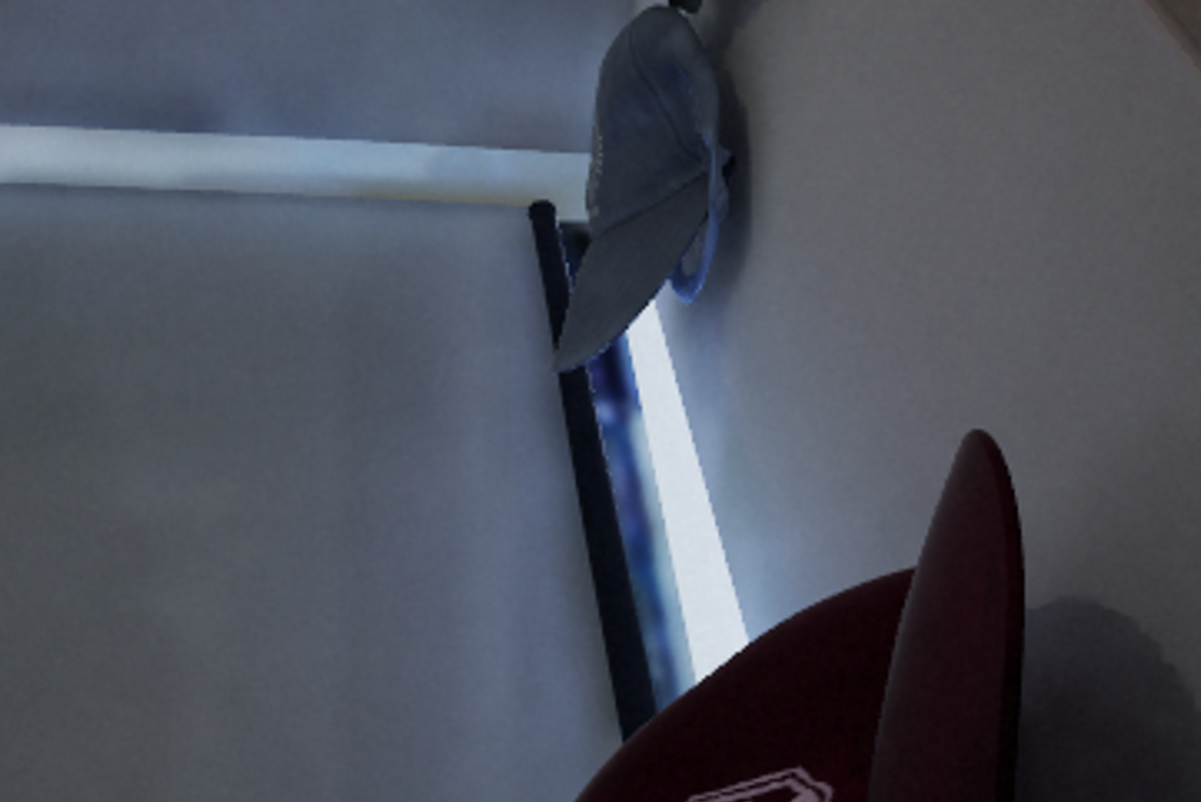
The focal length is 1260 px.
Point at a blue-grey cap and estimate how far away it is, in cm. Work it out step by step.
Position in the image: (633, 141)
Edge pixels: (633, 322), (684, 13)
Size in pixels = sqrt((684 - 633)**2 + (322 - 13)**2) = 313 px
Real size ~ 15.4 cm
Distance from the camera = focal length * real size / size in pixels = 1260 * 15.4 / 313 = 62.0 cm
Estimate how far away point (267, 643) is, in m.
0.66
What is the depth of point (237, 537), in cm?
71.2
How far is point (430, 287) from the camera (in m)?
0.92
